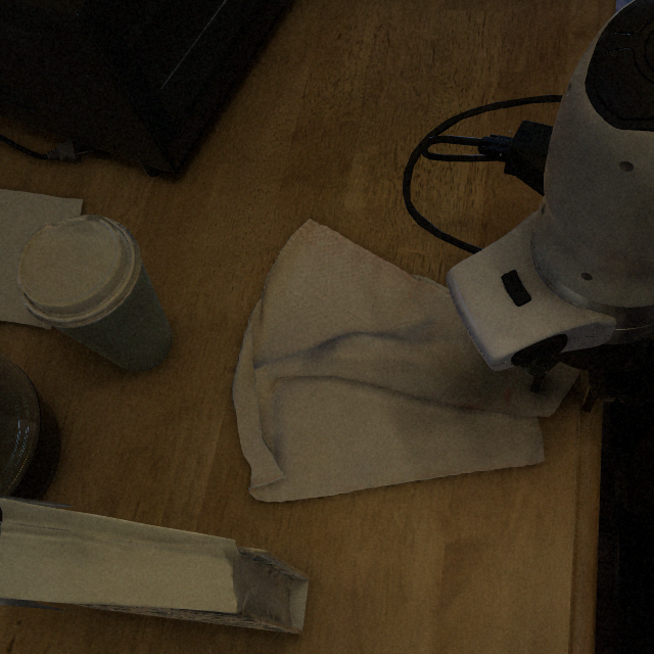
Work out how far the green cup located at (146, 332) is from the power cord located at (74, 148). Roughly 26.7 cm
From the camera, how far is the green cup located at (146, 332)? Roughly 61.2 cm
Which object, the power cord located at (74, 148) or the napkin holder located at (110, 563), has more distance to the camera? The power cord
